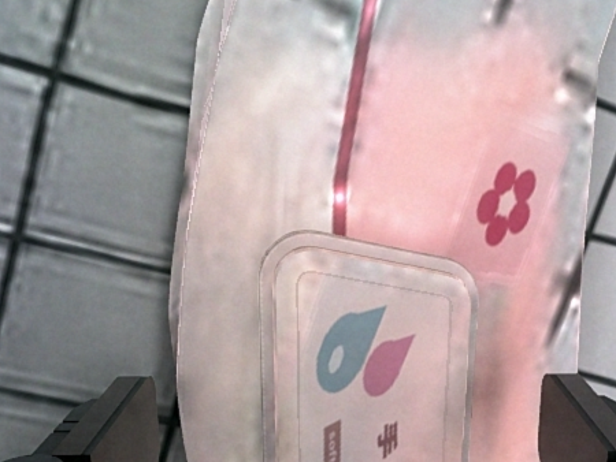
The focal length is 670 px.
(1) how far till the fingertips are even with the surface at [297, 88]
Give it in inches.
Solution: 0.4 in
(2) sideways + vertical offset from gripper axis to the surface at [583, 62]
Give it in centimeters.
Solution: 5.6 cm right; 7.7 cm up
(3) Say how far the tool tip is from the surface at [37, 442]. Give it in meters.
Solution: 0.083 m
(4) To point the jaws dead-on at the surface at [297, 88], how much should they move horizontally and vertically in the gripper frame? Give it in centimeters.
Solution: 1.1 cm left; 7.1 cm up
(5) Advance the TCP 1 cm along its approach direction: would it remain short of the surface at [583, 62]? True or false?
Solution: True
